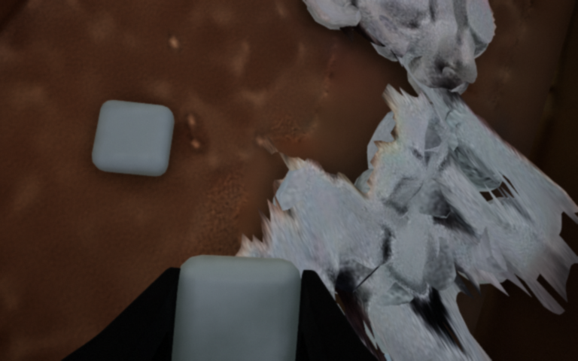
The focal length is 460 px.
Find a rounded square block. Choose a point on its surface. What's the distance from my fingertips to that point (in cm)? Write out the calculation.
Where the fingertips would meet: at (240, 286), depth ≈ 11.5 cm
Rounded square block: at (147, 134), depth ≈ 18.8 cm
Ahead = object depth - fingertip depth = 18.8 - 11.5 = 7.3 cm
Right of the fingertips ≈ -4.6 cm
Down from the fingertips ≈ -4.5 cm
Total distance = √(ahead² + right² + down²) = √(7.3² + (-4.6)² + (-4.5)²) = 9.7 cm
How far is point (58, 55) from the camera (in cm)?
20.7
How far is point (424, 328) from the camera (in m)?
0.172
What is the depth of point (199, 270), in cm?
10.8
